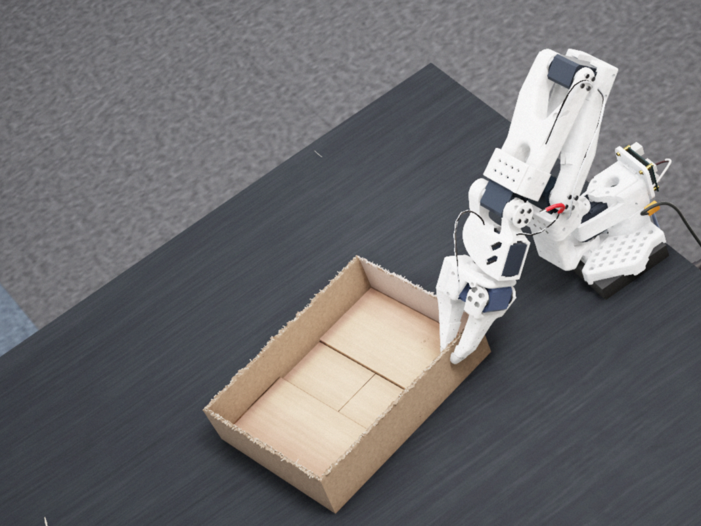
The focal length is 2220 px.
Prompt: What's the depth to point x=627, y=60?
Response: It's 10.0 ft away.

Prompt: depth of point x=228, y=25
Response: 11.0 ft from the camera.

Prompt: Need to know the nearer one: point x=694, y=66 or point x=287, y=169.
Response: Point x=287, y=169 is closer.

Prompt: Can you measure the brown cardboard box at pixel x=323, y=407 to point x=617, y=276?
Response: My estimate is 1.0 ft.

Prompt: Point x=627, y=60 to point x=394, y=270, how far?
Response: 2.9 ft

